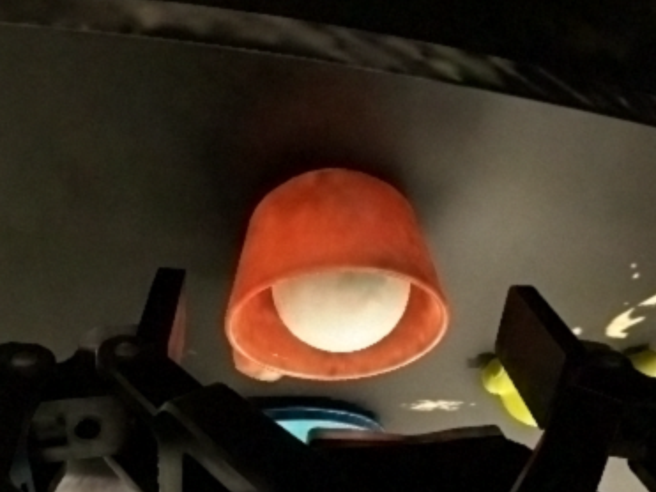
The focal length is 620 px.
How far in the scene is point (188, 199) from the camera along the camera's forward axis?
0.181m

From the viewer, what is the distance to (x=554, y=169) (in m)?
0.178

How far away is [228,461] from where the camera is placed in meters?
0.081

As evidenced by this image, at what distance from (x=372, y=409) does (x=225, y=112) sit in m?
0.202

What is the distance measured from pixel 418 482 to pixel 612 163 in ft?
0.421

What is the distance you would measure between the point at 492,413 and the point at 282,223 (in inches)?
8.76

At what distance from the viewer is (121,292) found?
22.0cm

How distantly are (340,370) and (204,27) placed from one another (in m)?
0.106

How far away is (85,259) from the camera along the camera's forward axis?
0.203 metres

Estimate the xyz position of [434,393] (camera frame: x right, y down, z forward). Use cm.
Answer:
(5.3, 7.3, 30.0)

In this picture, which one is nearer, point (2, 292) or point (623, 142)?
point (623, 142)

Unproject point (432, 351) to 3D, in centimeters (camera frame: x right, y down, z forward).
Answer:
(4.5, 4.5, 26.3)

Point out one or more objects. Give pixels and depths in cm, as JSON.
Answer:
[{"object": "red cup", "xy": [280, 236], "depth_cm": 15.2}]

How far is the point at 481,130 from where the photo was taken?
164 millimetres

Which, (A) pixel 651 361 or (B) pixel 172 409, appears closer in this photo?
(B) pixel 172 409

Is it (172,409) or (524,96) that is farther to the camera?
(524,96)

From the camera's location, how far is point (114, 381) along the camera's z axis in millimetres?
102

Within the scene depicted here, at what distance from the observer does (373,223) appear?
15.2 cm
